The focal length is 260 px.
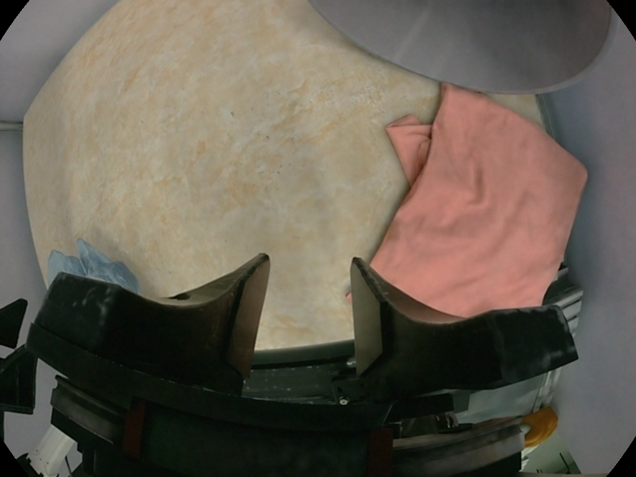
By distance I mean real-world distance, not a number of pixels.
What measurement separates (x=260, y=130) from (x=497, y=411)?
57.7 centimetres

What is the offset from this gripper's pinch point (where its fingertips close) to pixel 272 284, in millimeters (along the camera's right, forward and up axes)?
(-50, 166, -48)

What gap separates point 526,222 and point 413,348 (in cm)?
26.4

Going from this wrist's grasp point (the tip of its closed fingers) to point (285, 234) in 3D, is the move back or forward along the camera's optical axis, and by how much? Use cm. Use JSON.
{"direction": "forward", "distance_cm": 15.1}

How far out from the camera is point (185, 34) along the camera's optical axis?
0.255 metres

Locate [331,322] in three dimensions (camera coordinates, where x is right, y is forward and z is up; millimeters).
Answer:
(17, 305, -103)

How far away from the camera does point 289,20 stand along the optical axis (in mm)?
237

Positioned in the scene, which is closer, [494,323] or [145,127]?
[494,323]

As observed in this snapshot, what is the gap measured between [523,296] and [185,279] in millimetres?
444

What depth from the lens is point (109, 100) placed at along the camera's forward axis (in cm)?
29.1

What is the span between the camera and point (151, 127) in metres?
0.289

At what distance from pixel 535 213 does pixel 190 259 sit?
0.430 metres

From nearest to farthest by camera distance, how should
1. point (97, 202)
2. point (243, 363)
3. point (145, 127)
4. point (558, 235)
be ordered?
1. point (243, 363)
2. point (558, 235)
3. point (145, 127)
4. point (97, 202)

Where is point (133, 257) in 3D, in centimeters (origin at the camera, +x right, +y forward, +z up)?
(-29.1, 33.5, -3.0)

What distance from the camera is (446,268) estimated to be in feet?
0.797

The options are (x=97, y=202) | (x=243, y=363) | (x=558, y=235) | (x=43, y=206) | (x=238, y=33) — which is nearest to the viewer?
(x=243, y=363)

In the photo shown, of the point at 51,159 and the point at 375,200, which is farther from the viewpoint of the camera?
the point at 51,159

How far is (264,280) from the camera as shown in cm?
13.4

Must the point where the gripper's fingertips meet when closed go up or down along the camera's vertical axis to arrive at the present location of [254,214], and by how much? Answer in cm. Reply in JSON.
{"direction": "up", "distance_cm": 3.5}

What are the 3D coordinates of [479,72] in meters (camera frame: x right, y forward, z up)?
(0.172, 0.197, 0.177)

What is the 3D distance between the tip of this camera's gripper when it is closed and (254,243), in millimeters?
174

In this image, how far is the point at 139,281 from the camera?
0.343 meters

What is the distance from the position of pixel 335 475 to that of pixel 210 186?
31.7cm

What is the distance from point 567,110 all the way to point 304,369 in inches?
20.70

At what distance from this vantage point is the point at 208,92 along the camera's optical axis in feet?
0.883

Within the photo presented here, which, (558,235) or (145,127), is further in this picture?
(145,127)

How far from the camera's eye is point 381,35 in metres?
0.213
